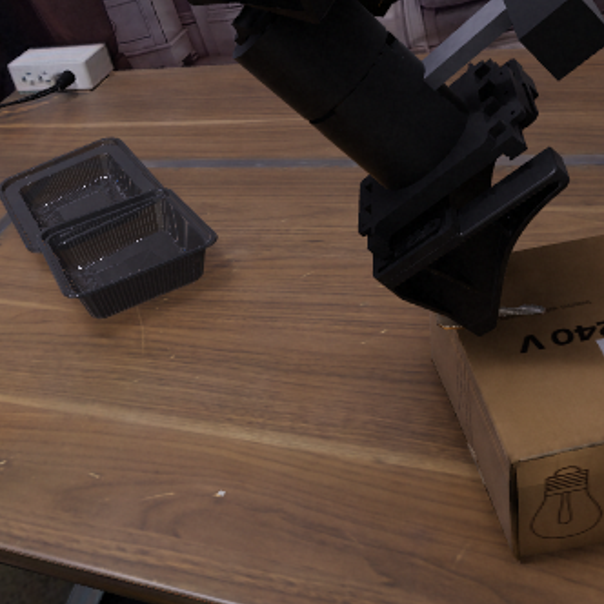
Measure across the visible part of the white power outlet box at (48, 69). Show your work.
Real size ~ 15.7 cm
Opposite edges: (9, 72), (112, 65)
Apparent size = sqrt((112 - 9)**2 + (72 - 65)**2) = 103 px
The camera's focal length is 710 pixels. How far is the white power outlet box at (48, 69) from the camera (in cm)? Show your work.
Depth = focal length * real size / apparent size = 710 * 15.7 / 103 = 108.2 cm
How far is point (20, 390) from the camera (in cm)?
57.1
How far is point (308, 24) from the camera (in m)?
0.30
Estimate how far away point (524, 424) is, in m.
0.35
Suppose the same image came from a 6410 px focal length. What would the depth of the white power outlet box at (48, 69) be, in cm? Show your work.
Depth = focal length * real size / apparent size = 6410 * 15.7 / 103 = 977.1 cm
